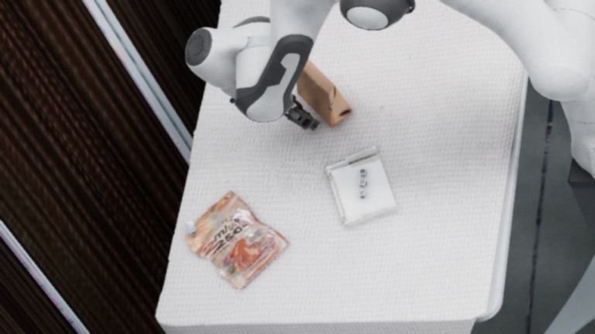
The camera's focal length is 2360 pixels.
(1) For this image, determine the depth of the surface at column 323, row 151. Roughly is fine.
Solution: Approx. 4.3 m
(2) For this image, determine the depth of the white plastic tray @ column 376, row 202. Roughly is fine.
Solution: Approx. 4.2 m
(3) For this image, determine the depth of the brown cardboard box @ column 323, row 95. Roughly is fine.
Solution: Approx. 4.3 m
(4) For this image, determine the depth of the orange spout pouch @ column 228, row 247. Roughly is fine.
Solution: Approx. 4.2 m
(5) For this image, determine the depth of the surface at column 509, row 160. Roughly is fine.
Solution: Approx. 4.2 m
